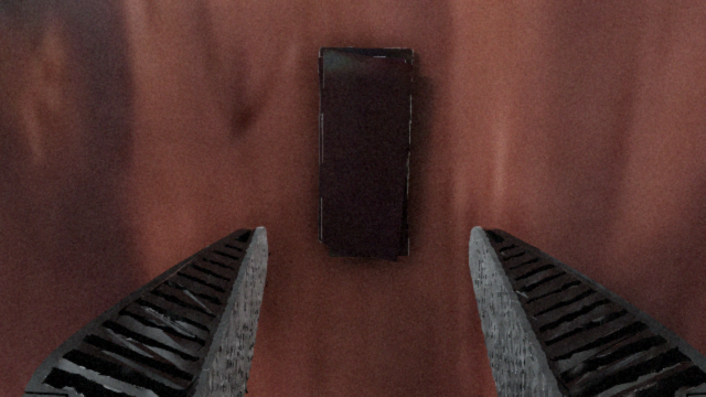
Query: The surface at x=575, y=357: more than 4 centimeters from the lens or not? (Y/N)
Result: Y
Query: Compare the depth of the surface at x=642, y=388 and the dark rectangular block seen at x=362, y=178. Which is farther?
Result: the dark rectangular block seen at x=362, y=178
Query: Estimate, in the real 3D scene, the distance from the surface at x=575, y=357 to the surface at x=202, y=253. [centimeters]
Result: 7.1 centimeters
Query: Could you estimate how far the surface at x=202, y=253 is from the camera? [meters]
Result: 0.110 meters
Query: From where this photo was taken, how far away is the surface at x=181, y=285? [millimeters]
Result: 101 millimeters
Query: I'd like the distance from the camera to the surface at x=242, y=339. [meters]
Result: 0.103 meters
